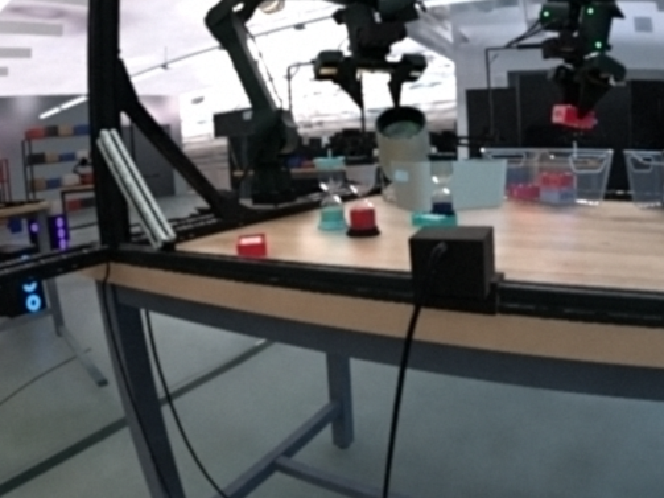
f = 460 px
Work out how far the surface at 210,367 is from the camera's viewpoint. Use m. No need to be exact. Answer in JSON.
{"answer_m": 1.94}
How far back from the lens is the surface at 396,464 in m? No need to be exact. Answer in JSON.
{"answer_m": 1.24}
How much greater is the camera distance to the surface at 225,381 than to the clear plastic bin at 570,176 in m? No need to be exact. Answer in JSON.
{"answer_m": 1.12}
